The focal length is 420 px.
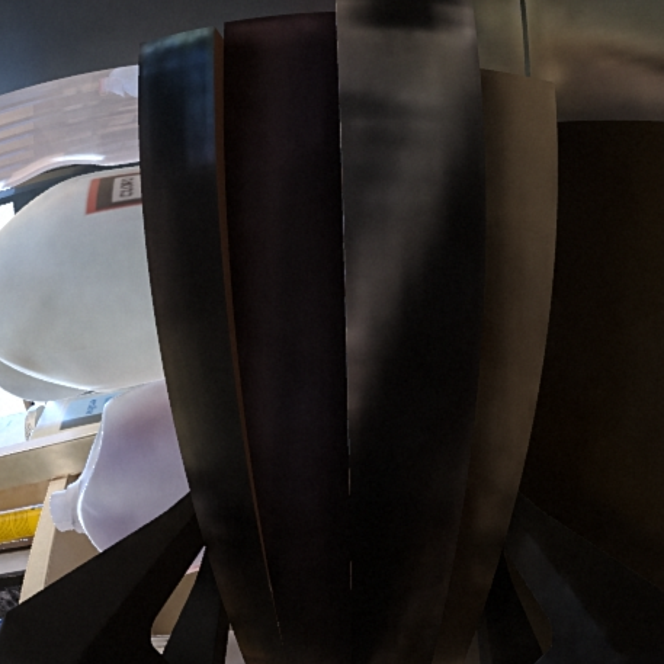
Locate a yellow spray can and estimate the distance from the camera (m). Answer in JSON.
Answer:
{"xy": [22, 528], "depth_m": 0.522}

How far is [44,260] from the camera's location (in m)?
0.193

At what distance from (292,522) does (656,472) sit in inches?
3.22

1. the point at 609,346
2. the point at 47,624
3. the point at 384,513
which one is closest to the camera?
the point at 47,624

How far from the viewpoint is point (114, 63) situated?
0.406 ft

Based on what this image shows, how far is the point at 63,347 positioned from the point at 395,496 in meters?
0.223

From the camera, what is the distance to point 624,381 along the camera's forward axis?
0.260 feet

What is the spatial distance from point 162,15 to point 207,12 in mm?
13

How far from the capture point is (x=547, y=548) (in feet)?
0.193

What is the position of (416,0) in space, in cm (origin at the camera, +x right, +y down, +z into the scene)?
(1.1, -4.8, 4.6)

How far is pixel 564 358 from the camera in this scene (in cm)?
9.7

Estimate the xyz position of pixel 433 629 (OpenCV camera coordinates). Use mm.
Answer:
(22, 61, 69)

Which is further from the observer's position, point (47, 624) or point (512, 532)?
point (512, 532)

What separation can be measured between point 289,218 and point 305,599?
0.264ft

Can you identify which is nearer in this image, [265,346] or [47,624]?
[47,624]

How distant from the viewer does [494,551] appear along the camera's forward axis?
74 millimetres

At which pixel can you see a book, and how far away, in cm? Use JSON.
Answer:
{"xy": [390, 121], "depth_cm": 5.0}

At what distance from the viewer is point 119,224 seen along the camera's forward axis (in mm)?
206

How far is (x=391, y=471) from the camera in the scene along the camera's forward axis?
0.200 feet
